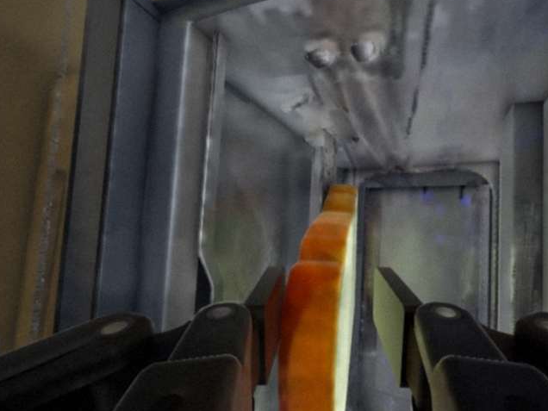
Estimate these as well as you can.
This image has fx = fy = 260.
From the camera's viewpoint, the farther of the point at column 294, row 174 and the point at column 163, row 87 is the point at column 294, row 174.
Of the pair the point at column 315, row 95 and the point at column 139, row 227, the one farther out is the point at column 315, row 95.
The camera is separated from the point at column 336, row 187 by 18.6 cm.
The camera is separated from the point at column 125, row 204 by 10.5 cm.
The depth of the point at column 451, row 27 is 8.7 cm.
